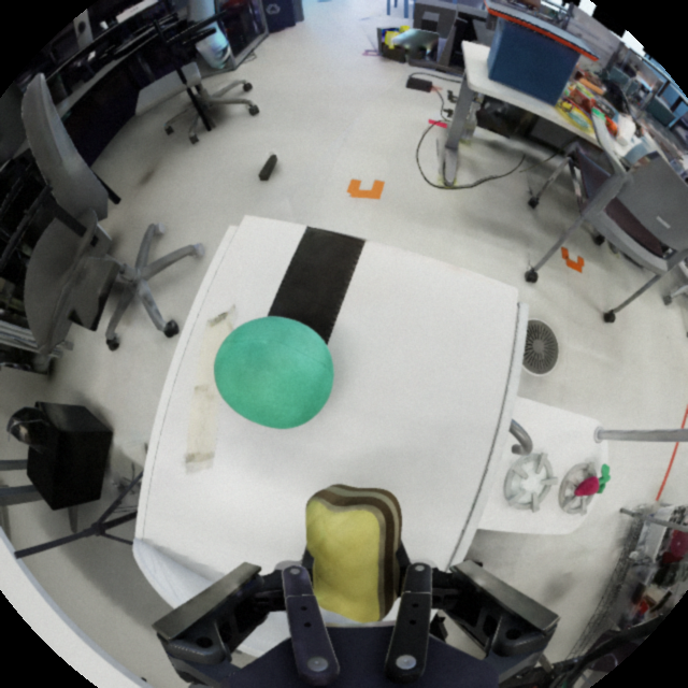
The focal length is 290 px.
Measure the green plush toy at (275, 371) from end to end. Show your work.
Actual size ~ 6.5 cm
Edges: (217, 352), (331, 390)
Size in the image = sqrt((331 - 217)**2 + (390 - 352)**2) = 120 px
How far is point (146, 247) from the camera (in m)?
1.089
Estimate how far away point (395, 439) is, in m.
0.184
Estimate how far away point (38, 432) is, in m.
0.644
